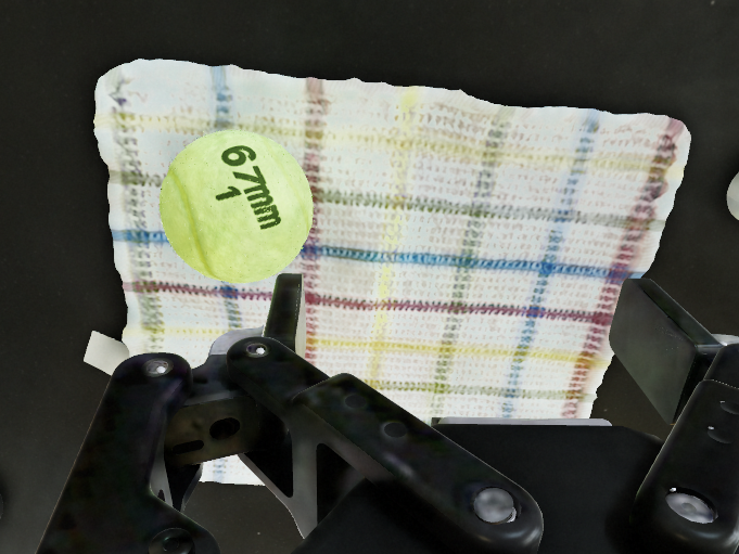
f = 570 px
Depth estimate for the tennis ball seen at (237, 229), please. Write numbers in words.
Nine inches
